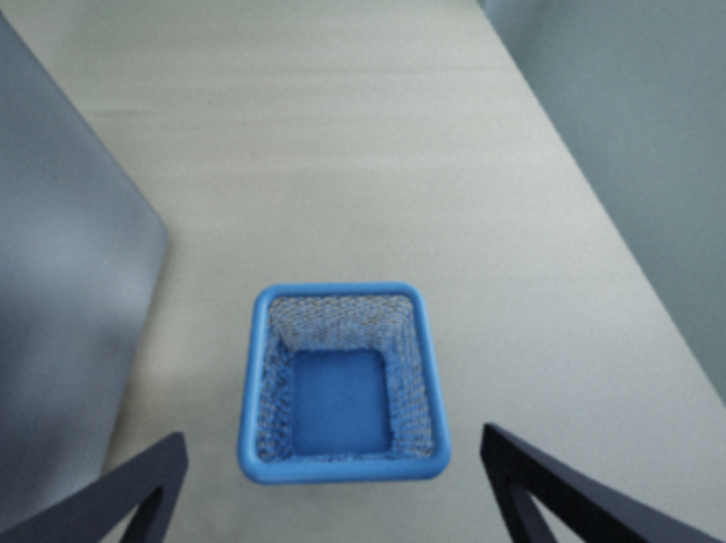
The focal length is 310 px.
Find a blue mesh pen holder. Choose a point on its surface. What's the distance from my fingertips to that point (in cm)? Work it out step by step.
Where the fingertips would meet: at (334, 444), depth ≈ 10.3 cm
Blue mesh pen holder: at (340, 440), depth ≈ 19.4 cm
Ahead = object depth − fingertip depth = 19.4 − 10.3 = 9.1 cm
Right of the fingertips ≈ 0.3 cm
Down from the fingertips ≈ 4.9 cm
Total distance = √(ahead² + right² + down²) = √(9.1² + 0.3² + 4.9²) = 10.3 cm
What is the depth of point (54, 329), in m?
0.154
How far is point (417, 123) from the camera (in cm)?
35.8
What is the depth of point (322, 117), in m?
0.363
